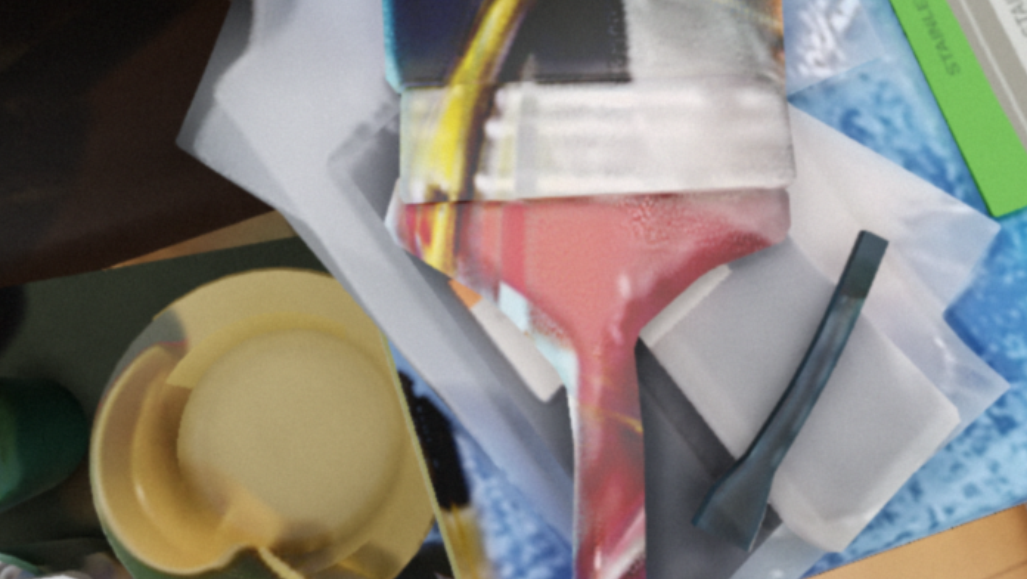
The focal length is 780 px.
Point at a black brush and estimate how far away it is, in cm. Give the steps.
Pixel: (737, 519)
Endpoints: (719, 537), (866, 230)
Span in pixels = √((866 - 719)² + (537 - 230)²) = 340 px
Real span ≈ 9.0 cm
Depth = focal length · real span / span in pixels = 780 · 9.0 / 340 = 20.6 cm
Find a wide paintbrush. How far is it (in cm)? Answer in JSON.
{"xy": [619, 157], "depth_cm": 20.0}
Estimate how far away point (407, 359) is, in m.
0.225
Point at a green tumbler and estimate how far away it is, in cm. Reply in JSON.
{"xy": [8, 439], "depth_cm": 42.0}
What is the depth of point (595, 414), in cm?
19.7
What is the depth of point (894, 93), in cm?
23.5
